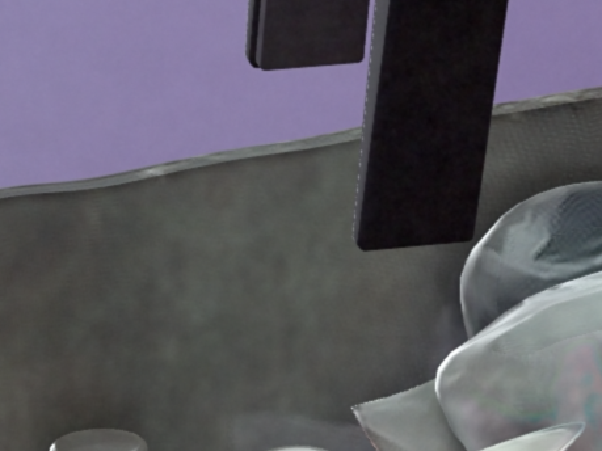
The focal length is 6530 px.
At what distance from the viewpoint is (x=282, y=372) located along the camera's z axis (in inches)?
53.49

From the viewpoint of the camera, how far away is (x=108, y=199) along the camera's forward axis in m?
1.32

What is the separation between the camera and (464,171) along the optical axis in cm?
115.0

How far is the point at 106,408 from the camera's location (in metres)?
1.34

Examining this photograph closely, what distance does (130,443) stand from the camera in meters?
1.33

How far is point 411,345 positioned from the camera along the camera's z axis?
1.37m

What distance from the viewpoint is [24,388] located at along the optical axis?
4.374 feet

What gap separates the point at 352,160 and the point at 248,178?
24 mm

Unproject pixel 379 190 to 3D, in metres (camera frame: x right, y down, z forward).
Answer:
(0.014, -0.006, 1.146)

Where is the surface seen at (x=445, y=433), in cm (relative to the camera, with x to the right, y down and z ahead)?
(2.9, 4.2, 132.7)

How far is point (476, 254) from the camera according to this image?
4.440 ft

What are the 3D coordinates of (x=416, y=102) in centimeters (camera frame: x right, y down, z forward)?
(2.0, -2.1, 113.7)

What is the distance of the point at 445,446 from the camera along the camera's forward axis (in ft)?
4.35
